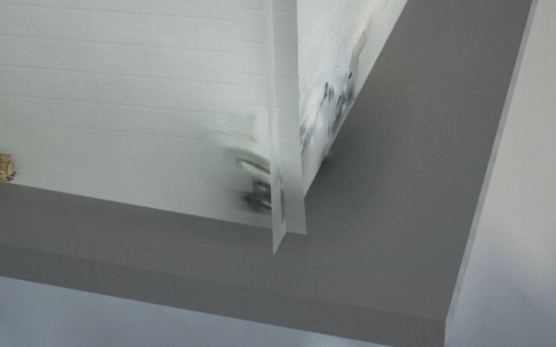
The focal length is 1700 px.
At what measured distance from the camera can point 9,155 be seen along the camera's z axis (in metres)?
3.634

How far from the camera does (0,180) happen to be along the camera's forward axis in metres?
3.653

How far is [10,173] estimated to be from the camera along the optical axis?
11.989 feet

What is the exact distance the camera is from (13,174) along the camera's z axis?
3675 mm
